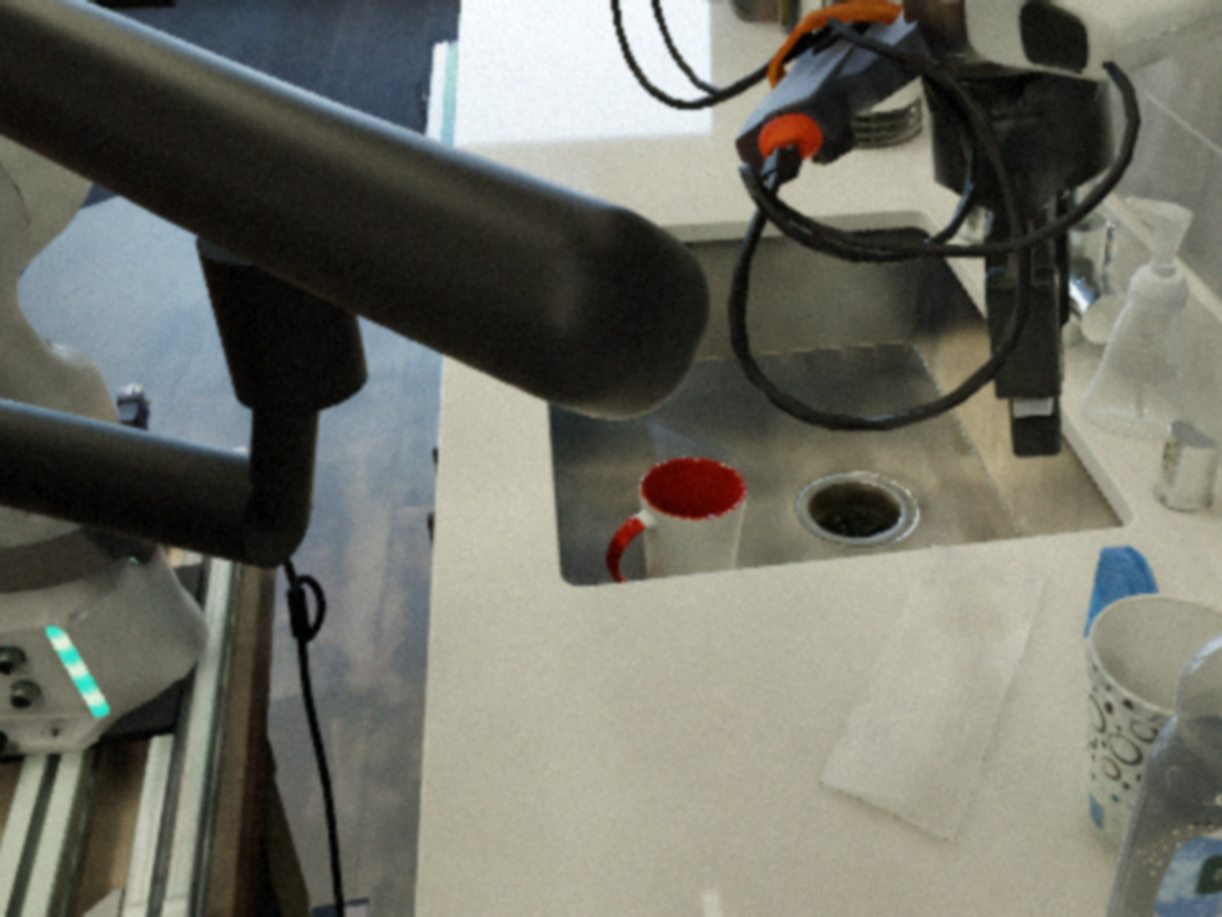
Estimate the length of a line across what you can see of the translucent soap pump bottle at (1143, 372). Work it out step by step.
Actual size ≈ 6.2 cm
Edges: (1099, 364), (1180, 380)
Size in the image = √((1180 - 1099)² + (380 - 364)²) = 83 px
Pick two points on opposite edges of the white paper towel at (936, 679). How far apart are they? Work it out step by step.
Actual size ≈ 8.3 cm
Edges: (878, 653), (1000, 708)
Size in the image = √((1000 - 878)² + (708 - 653)²) = 134 px
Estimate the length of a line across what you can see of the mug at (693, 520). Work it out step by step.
Actual size ≈ 9.4 cm
Edges: (626, 520), (743, 520)
Size in the image = 743 - 626 = 117 px
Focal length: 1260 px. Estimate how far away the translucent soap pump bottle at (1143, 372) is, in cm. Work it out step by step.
Depth = focal length · actual size / size in the image = 1260 · 6.2 / 83 = 94.1 cm
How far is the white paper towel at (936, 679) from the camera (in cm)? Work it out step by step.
Depth = focal length · actual size / size in the image = 1260 · 8.3 / 134 = 78.0 cm
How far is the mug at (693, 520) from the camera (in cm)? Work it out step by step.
Depth = focal length · actual size / size in the image = 1260 · 9.4 / 117 = 101.2 cm
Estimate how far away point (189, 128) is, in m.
0.206
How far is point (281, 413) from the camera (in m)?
0.228
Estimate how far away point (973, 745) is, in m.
0.732
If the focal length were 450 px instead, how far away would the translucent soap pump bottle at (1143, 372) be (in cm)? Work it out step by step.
Depth = focal length · actual size / size in the image = 450 · 6.2 / 83 = 33.6 cm
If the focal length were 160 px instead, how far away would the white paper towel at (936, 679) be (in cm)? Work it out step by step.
Depth = focal length · actual size / size in the image = 160 · 8.3 / 134 = 9.9 cm
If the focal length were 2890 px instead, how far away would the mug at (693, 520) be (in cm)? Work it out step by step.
Depth = focal length · actual size / size in the image = 2890 · 9.4 / 117 = 232.2 cm
